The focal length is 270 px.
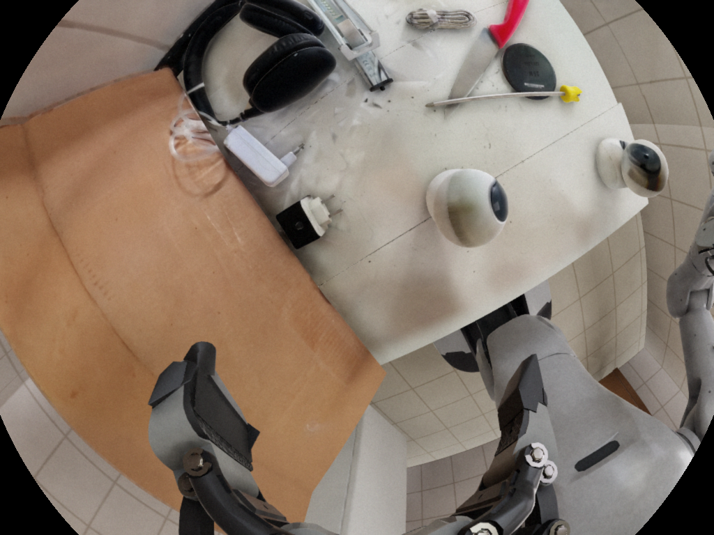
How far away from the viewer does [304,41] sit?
20.3cm

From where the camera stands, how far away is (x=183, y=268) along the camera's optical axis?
0.766 ft

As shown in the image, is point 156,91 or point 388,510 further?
point 388,510

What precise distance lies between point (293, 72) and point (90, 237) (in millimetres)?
261

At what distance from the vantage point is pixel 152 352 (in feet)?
0.628

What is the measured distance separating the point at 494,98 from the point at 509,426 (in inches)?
13.58

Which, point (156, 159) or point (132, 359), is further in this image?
point (156, 159)

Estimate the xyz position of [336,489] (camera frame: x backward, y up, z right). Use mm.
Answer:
(-1146, -1267, -117)

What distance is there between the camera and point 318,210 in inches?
12.60

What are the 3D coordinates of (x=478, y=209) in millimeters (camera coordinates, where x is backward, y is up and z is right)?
(-214, 51, 107)

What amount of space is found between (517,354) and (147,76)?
811 mm

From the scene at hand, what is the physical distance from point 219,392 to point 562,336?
2.336ft

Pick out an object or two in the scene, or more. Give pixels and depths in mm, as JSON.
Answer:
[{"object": "yellow handled screwdriver", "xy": [572, 96], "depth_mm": 219}, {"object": "black headphones", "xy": [291, 82], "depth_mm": 225}, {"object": "light fixture", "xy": [354, 36], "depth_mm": 221}, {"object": "bundled grey cord", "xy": [451, 19], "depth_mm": 211}, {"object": "black round disc", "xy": [529, 69], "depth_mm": 229}]

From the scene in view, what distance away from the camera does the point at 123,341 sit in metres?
0.172

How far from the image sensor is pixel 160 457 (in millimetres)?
49

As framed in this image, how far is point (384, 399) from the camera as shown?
1.787 m

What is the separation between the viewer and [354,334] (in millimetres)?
382

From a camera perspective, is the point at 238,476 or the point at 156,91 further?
the point at 156,91
